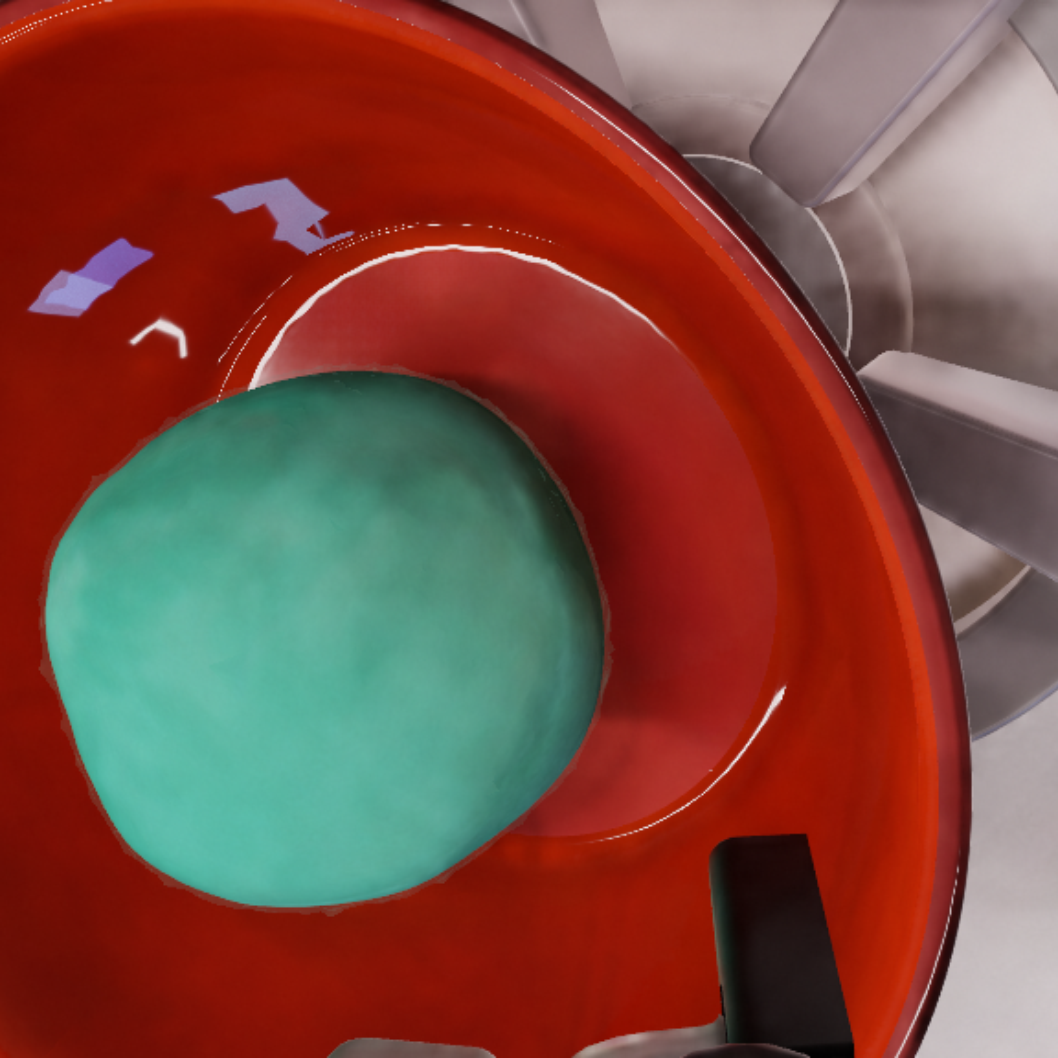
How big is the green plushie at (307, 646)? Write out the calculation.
Actual span ~ 6.5 cm
Opposite edges: (69, 742), (587, 535)
Apparent span = sqrt((587 - 69)**2 + (742 - 535)**2) = 558 px
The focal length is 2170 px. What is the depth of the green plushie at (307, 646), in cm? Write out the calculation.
Depth = focal length * actual span / apparent span = 2170 * 6.5 / 558 = 25.3 cm
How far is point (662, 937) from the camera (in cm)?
27.8
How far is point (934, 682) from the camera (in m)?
0.20
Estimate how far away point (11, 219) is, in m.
0.26
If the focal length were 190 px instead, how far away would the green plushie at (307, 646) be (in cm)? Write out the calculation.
Depth = focal length * actual span / apparent span = 190 * 6.5 / 558 = 2.2 cm
